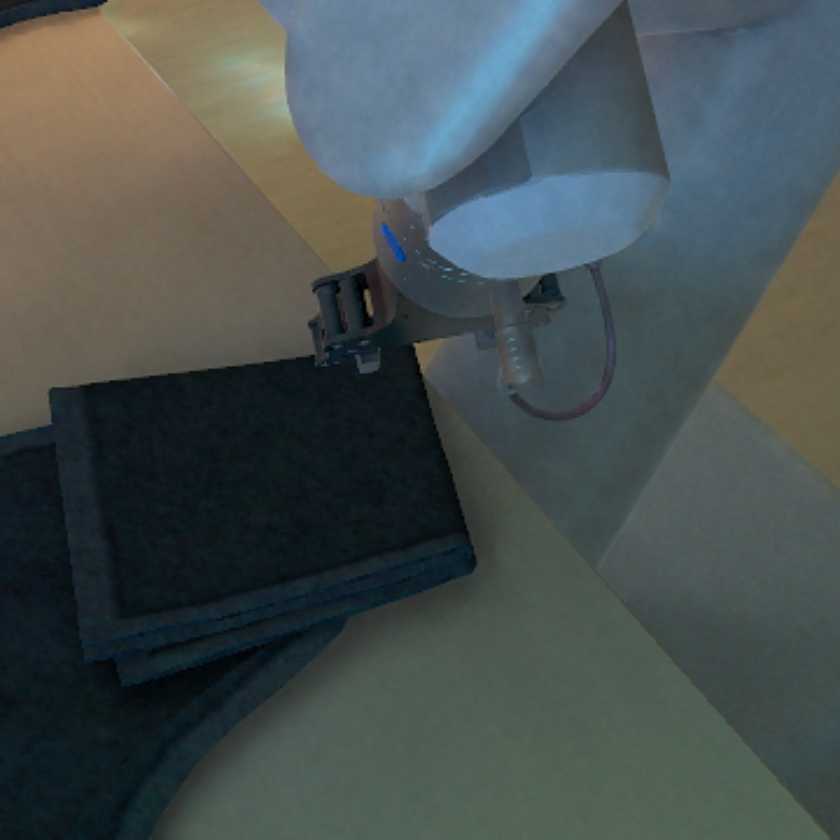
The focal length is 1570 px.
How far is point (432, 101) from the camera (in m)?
0.317
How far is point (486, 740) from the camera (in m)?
0.539
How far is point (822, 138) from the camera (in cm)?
95.4
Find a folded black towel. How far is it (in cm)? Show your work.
Pixel: (206, 484)
Endpoints: (67, 539), (454, 487)
Apparent span = √((454 - 67)² + (539 - 487)²) = 390 px
True span ≈ 15.1 cm
Distance = focal length × true span / apparent span = 1570 × 15.1 / 390 = 60.8 cm
